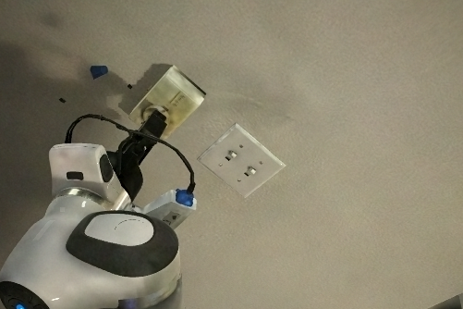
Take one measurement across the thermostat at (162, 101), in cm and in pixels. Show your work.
Actual size ≈ 7.1 cm
Edges: (149, 89), (183, 120)
Size in pixels = √((183 - 149)² + (120 - 89)²) = 46 px
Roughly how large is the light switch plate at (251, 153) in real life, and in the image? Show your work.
Actual size ≈ 11.6 cm
Edges: (216, 140), (264, 182)
Size in pixels = √((264 - 216)² + (182 - 140)²) = 64 px
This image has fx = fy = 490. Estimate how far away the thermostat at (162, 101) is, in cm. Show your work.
Distance = focal length × actual size / size in pixels = 490 × 7.1 / 46 = 75.6 cm
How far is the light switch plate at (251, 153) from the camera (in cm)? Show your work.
Distance = focal length × actual size / size in pixels = 490 × 11.6 / 64 = 88.8 cm
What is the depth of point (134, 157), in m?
0.66
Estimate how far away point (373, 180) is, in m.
0.85
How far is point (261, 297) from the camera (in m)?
1.09
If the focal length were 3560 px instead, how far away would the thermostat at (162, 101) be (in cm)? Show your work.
Distance = focal length × actual size / size in pixels = 3560 × 7.1 / 46 = 549.5 cm
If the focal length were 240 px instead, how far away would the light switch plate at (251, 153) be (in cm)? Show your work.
Distance = focal length × actual size / size in pixels = 240 × 11.6 / 64 = 43.5 cm
